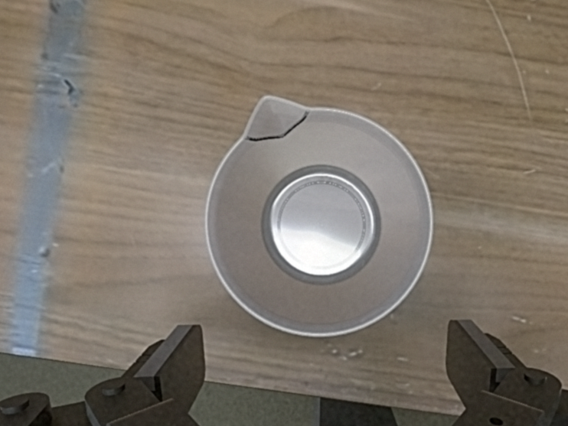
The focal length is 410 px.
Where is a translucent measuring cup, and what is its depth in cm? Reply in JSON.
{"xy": [330, 215], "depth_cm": 23.0}
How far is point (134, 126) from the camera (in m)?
0.224
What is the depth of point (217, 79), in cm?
22.4
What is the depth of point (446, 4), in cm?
22.6
